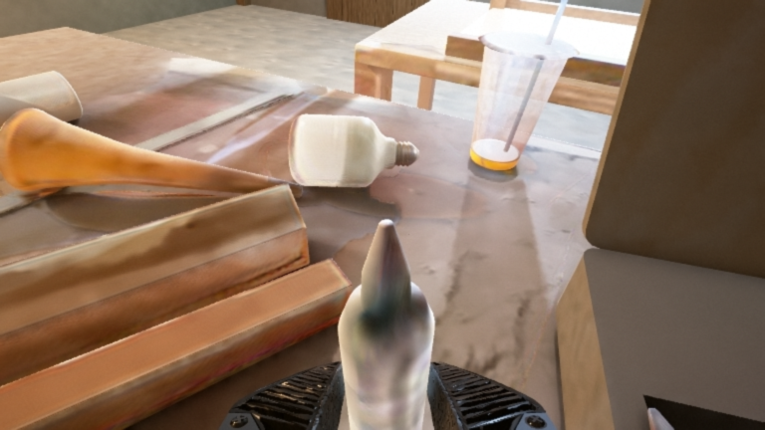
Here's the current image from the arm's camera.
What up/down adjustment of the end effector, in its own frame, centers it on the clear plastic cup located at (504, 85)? 176 millimetres up.
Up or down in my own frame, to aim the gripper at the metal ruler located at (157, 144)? Up.
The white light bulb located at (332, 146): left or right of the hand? Left.
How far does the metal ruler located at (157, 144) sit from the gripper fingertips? 436 millimetres.
